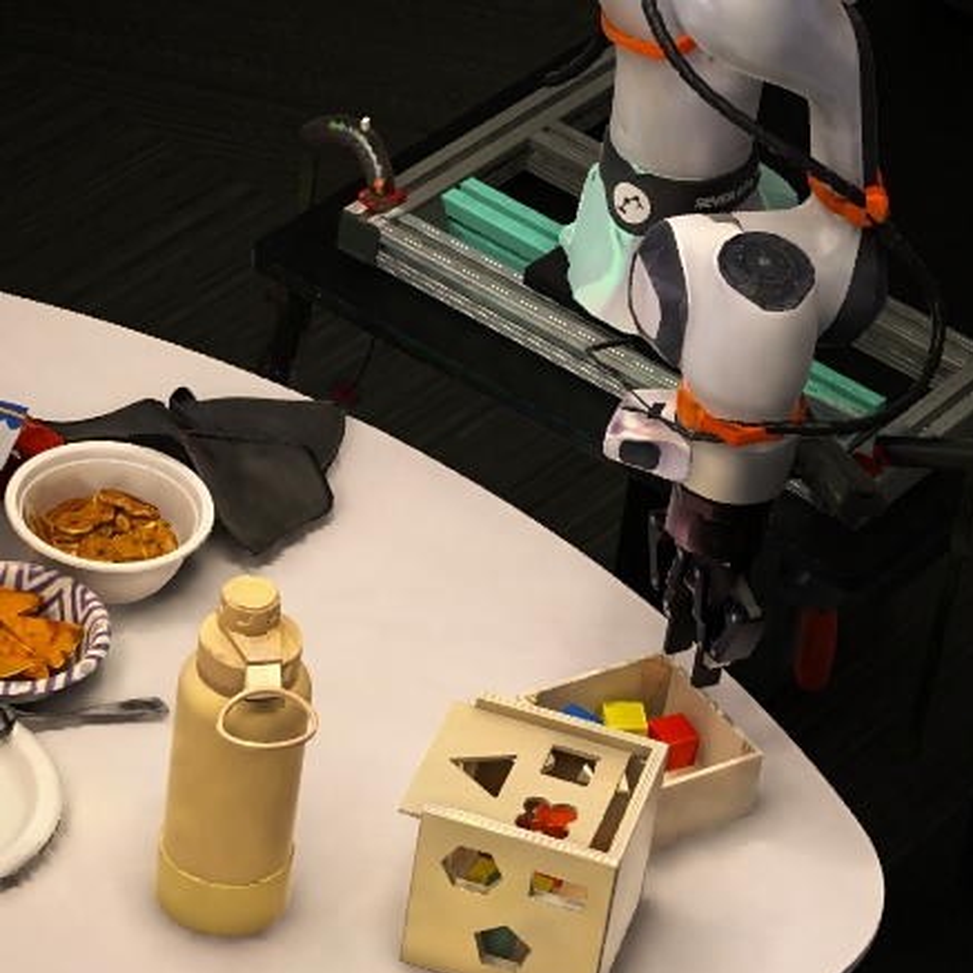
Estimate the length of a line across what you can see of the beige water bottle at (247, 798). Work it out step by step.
True size ≈ 8.9 cm
Endpoints: (167, 789), (297, 805)
Size in pixels = √((297 - 167)² + (805 - 789)²) = 131 px
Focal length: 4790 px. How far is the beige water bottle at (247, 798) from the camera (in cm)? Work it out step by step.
Depth = focal length × true size / size in pixels = 4790 × 8.9 / 131 = 325.4 cm
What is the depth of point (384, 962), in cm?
332.0
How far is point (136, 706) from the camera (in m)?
3.482
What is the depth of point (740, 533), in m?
3.362
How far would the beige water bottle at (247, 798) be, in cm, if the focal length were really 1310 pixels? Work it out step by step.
Depth = focal length × true size / size in pixels = 1310 × 8.9 / 131 = 89.0 cm
